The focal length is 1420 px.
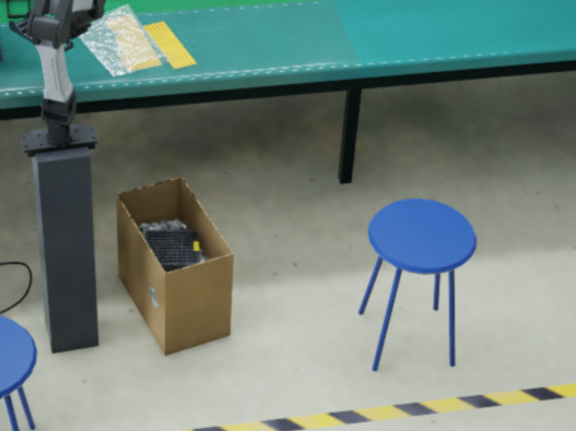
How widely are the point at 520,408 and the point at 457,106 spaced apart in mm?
1480

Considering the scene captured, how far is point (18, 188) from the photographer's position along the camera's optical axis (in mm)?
4800

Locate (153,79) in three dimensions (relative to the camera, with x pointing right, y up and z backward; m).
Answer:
(-0.385, 0.391, -4.062)

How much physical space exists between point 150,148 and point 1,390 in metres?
1.618

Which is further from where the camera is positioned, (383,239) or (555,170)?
(555,170)

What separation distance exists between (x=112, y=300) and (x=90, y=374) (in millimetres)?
315

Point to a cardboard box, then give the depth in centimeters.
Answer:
[195,292], 414.4 centimeters

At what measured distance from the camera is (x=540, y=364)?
4.318 meters

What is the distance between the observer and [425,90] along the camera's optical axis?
535.8 cm

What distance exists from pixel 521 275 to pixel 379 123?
88.7 centimetres

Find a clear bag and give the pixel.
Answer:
(126, 39)

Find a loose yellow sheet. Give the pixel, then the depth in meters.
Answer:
[175,57], 4.145 meters

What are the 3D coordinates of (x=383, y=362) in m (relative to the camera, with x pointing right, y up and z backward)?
(0.287, -0.446, -4.289)

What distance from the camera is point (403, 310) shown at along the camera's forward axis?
4.463 m

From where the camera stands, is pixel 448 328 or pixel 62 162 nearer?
pixel 62 162

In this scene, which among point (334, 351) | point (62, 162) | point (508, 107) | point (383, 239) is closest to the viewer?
point (62, 162)

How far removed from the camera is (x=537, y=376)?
4.280 m

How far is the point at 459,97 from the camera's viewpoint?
17.499ft

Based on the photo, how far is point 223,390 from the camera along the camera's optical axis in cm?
417.1

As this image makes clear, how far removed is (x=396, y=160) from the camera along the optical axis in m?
5.026
